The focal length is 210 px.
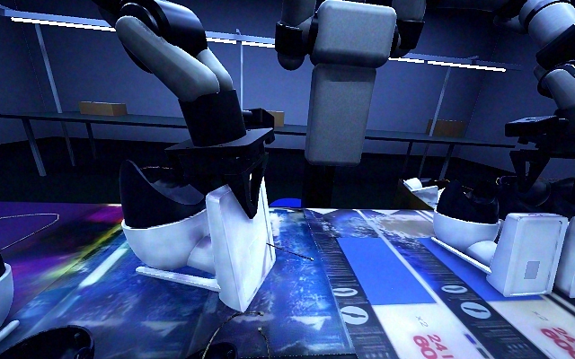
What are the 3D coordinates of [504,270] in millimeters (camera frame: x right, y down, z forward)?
(369, 155, 359)

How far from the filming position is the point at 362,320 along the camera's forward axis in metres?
0.302

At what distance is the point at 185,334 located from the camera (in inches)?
10.55

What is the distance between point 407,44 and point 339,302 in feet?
2.110

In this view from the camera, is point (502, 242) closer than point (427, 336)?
No

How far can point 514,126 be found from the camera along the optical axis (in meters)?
0.334

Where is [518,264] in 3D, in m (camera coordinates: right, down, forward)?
(0.391, 0.144, 0.357)

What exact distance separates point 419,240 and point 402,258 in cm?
10.2

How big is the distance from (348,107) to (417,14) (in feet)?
0.883

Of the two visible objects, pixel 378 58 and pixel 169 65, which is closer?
pixel 169 65

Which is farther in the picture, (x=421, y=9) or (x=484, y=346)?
(x=421, y=9)

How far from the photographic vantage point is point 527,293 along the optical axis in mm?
368

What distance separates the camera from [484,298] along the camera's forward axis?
0.355m

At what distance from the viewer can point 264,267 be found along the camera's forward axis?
29.8 centimetres

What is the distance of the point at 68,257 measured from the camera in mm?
379

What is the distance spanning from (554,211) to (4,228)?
1.202 meters

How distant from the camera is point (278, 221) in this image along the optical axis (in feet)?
1.800
